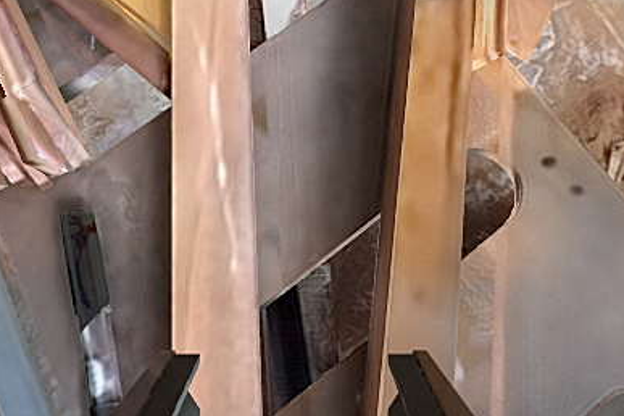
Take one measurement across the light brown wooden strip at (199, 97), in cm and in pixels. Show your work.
True size ≈ 3.6 cm
Endpoints: (171, 98), (251, 96)
Size in pixels = √((251 − 171)² + (98 − 96)²) = 80 px
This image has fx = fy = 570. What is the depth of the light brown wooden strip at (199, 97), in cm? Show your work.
Depth = focal length × true size ÷ size in pixels = 570 × 3.6 ÷ 80 = 25.6 cm
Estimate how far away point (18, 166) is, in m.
0.27
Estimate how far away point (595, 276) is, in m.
0.27
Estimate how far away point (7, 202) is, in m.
0.28
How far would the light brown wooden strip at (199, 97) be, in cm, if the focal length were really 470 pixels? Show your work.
Depth = focal length × true size ÷ size in pixels = 470 × 3.6 ÷ 80 = 21.1 cm
